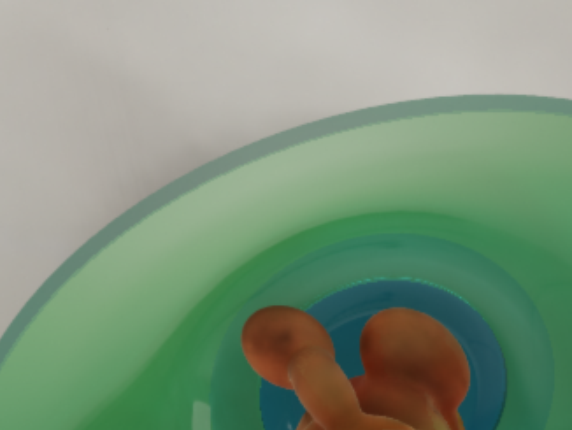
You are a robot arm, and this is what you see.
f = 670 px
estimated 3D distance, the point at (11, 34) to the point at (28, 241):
52 mm
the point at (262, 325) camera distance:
151 mm
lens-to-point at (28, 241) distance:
160 mm
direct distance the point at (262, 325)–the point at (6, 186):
72 mm
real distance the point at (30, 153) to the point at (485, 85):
113 mm
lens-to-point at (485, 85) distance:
154 mm
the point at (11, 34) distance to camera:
152 mm
